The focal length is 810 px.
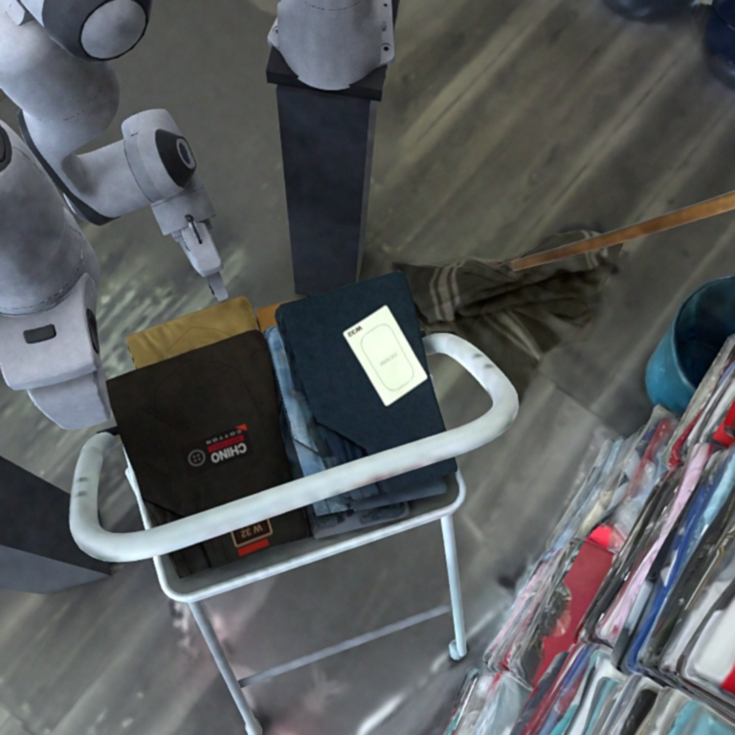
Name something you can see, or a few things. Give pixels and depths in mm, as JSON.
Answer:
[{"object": "mop", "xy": [532, 321], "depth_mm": 1867}, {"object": "navy folded pants", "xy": [344, 393], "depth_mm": 995}, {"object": "folded jeans", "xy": [306, 456], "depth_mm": 999}]

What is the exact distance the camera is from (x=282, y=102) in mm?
1217

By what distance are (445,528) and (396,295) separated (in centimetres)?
46.8

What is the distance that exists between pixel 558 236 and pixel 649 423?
58.1 centimetres

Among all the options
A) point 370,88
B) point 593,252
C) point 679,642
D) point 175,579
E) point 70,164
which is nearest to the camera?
point 679,642

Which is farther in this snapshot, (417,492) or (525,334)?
(525,334)

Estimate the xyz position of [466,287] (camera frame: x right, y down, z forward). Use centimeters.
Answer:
(22.2, -17.9, 181.6)

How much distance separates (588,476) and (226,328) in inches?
35.54

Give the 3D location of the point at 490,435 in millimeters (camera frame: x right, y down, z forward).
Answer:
(119, 66, 786)

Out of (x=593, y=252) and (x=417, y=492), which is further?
(x=593, y=252)

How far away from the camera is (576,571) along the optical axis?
1.320m

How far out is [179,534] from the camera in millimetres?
731

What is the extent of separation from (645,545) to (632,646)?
0.193 meters

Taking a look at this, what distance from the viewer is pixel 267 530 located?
95.7 centimetres

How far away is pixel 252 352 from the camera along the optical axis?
1.027 meters

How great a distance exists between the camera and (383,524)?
100.1cm

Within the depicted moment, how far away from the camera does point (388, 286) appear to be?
1045 millimetres

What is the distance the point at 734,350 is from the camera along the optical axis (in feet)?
4.195
